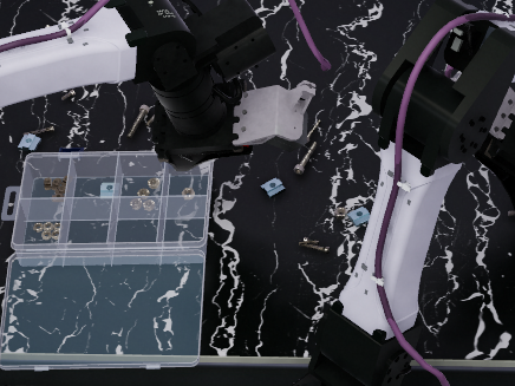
Do you know how wide the clear compartment box at x=93, y=283 is, in feet?

0.7

How far does the clear compartment box at x=93, y=283 lie from the point of view of this shot, in feet?

7.3

